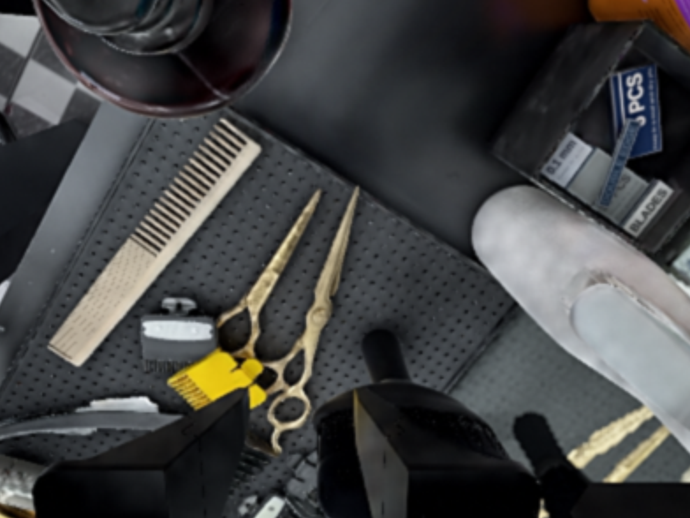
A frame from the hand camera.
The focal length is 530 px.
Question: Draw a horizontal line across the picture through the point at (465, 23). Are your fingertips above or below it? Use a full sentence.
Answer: In the picture, the fingertips are below the point at (465, 23).

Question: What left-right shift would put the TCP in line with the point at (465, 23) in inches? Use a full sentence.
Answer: Lining my fingers up with the point at (465, 23) takes a sideways move of 3.4 inches right.

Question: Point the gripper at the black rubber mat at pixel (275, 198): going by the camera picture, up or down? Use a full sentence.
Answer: To aim directly at the black rubber mat at pixel (275, 198), the end effector must shift, in its own camera frame, up.

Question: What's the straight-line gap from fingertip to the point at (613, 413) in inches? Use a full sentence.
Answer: Distance from the claw tips to the point at (613, 413) is estimated at 6.2 inches.

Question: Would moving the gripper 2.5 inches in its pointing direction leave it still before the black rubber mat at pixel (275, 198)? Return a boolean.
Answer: true

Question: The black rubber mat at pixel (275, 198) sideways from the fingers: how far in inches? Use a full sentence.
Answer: In the left-right direction, the black rubber mat at pixel (275, 198) is displaced from the claw by 0.8 inches left.

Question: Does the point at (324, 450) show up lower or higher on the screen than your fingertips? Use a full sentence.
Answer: The point at (324, 450) is lower in the 2D image.

